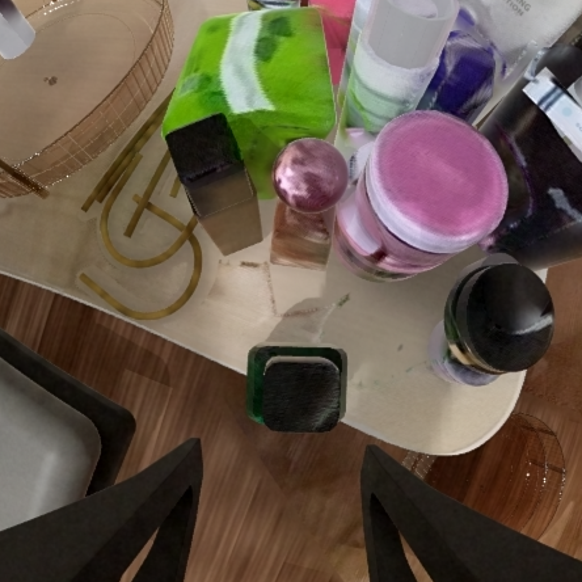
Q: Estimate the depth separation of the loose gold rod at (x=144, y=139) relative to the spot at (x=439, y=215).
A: around 4.5 inches
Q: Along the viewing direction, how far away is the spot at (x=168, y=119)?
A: around 7.0 inches
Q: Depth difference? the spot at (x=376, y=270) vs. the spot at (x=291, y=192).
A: around 2.5 inches
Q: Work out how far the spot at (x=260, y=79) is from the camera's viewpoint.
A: around 6.9 inches
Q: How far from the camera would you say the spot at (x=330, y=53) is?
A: around 9.3 inches
